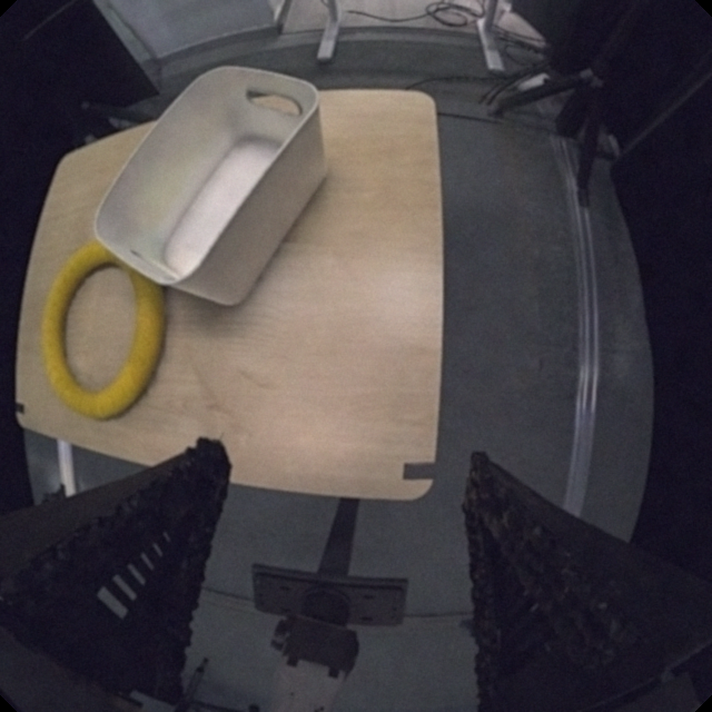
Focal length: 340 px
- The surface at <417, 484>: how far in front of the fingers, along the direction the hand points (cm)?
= 21.8
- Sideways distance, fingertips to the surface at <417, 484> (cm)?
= 6.7 to the right
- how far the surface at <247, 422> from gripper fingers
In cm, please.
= 34.4
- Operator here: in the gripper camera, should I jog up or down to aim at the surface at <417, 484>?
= down
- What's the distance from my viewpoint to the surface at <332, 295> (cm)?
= 40.8
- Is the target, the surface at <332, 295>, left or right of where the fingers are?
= left
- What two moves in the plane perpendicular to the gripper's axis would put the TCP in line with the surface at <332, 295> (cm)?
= 4.4 to the left, then 3.7 down
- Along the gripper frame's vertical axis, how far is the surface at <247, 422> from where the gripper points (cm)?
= 17.9 down
